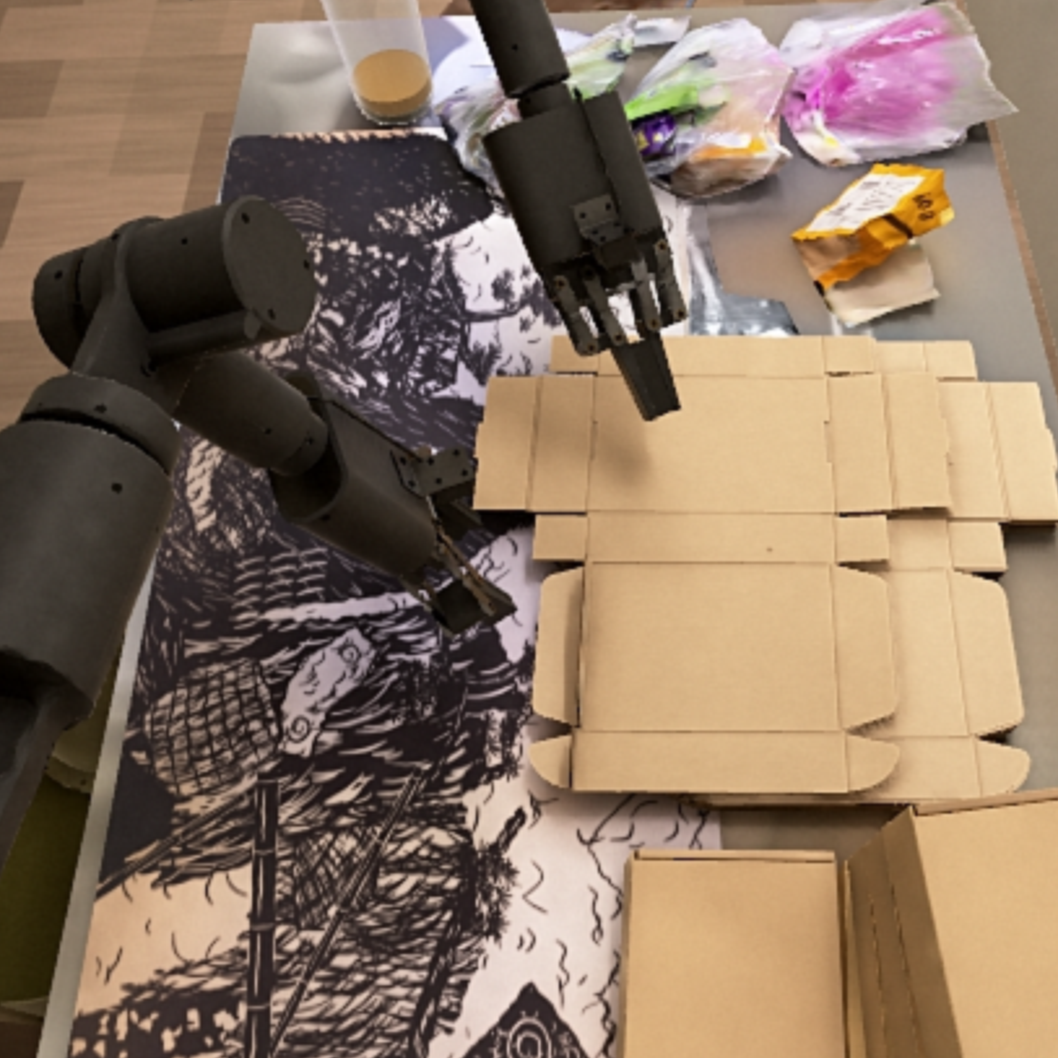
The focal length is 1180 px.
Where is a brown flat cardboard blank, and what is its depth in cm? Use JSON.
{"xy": [729, 575], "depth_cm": 82.5}
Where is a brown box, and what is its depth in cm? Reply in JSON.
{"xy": [869, 965], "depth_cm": 65.7}
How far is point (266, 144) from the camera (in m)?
1.081
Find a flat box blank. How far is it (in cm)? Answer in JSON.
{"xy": [1017, 464], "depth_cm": 87.7}
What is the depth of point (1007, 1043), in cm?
54.8
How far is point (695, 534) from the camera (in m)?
0.842
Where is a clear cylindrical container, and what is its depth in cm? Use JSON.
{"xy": [396, 84], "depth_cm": 105.4}
